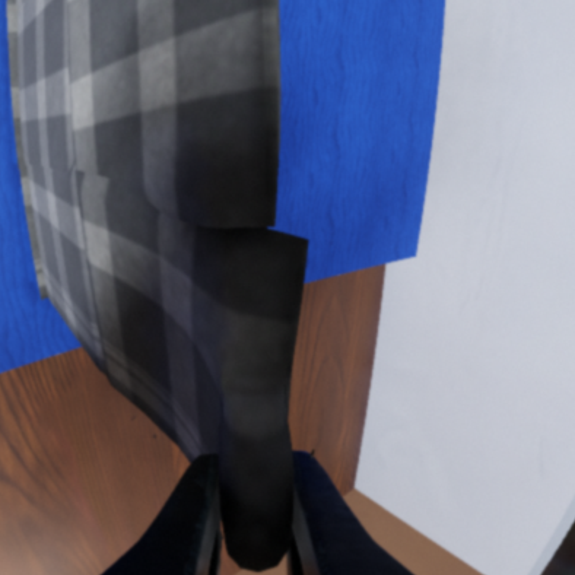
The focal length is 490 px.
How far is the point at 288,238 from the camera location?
0.270 ft

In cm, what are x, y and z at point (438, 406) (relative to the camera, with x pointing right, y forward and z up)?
(21.9, 66.9, -16.5)

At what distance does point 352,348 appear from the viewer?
0.686 m

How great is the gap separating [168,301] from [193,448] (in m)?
0.041

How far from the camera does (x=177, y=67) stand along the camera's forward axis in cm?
9.2

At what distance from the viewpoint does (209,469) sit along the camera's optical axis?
79mm

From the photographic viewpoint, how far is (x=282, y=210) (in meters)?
0.356

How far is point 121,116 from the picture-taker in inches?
4.32

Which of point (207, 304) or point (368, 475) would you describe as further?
point (368, 475)

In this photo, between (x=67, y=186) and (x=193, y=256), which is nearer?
(x=193, y=256)

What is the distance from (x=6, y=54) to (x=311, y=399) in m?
0.558

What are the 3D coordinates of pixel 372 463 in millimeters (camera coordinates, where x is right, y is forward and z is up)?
(150, 797, -298)

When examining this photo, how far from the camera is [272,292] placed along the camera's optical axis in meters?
0.083

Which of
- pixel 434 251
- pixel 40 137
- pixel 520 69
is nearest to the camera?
pixel 40 137

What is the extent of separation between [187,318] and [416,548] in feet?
2.553

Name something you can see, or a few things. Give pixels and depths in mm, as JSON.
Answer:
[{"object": "shirt", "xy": [156, 145], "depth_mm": 101}]

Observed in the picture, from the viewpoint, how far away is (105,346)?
151 mm

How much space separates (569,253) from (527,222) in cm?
6.0
